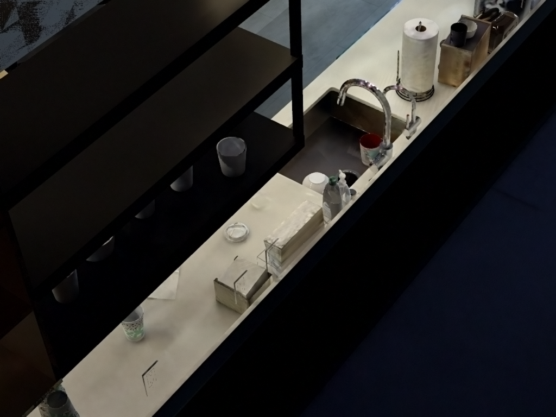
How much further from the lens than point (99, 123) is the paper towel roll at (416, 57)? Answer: The paper towel roll at (416, 57) is 177cm farther back.
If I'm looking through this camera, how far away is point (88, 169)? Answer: Estimated at 274cm.
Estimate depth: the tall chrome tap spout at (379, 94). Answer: 387cm from the camera.
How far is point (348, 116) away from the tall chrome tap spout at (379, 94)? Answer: 66cm or so.
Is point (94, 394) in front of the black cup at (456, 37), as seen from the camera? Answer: yes
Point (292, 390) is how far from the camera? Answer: Somewhere near 415cm.
